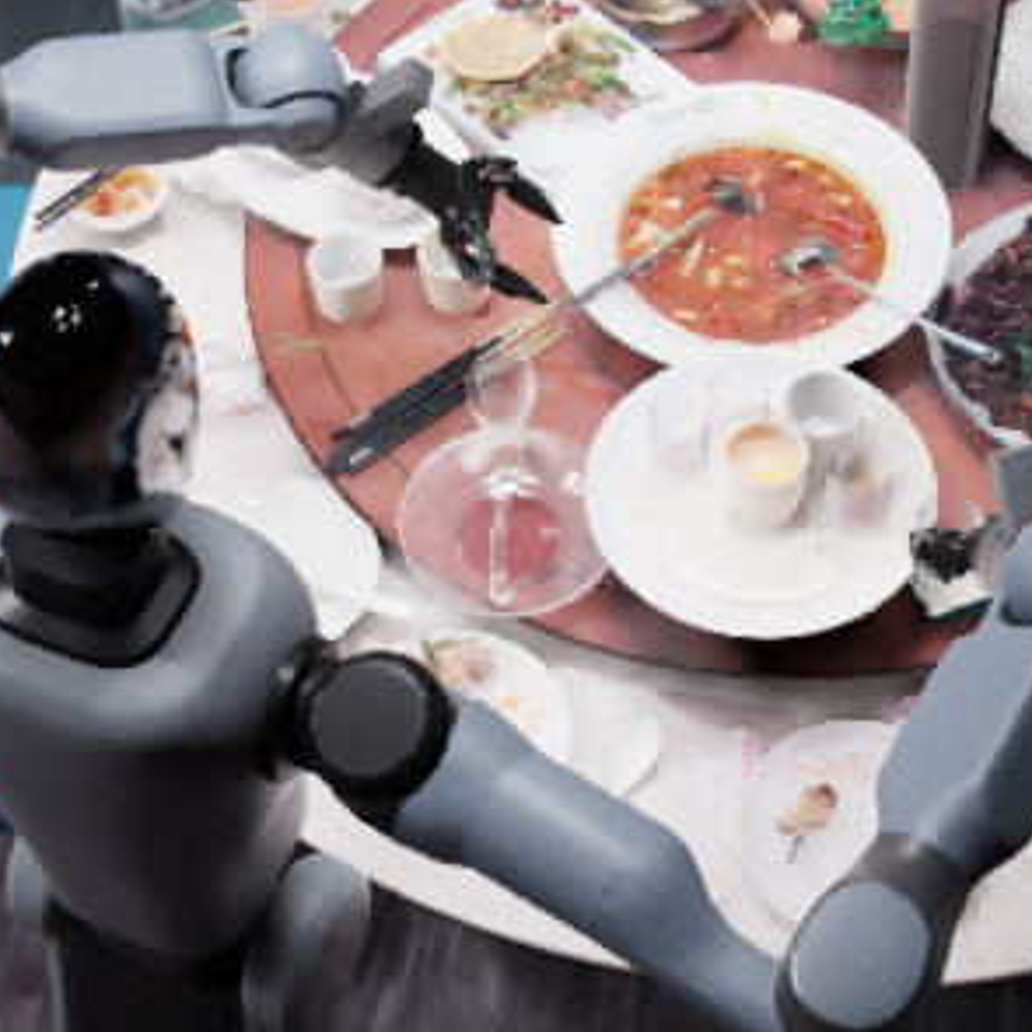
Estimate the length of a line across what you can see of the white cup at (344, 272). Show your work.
True size ≈ 9.2 cm
Endpoints: (344, 231), (344, 324)
Size in the image = 324 − 231 = 93 px
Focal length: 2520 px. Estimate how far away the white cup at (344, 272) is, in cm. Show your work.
Distance = focal length × true size / size in the image = 2520 × 9.2 / 93 = 249.3 cm
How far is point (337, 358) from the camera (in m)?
2.46
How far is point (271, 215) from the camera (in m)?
2.55
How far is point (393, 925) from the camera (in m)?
2.93
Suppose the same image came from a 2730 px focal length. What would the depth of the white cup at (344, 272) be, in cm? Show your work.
Distance = focal length × true size / size in the image = 2730 × 9.2 / 93 = 270.1 cm
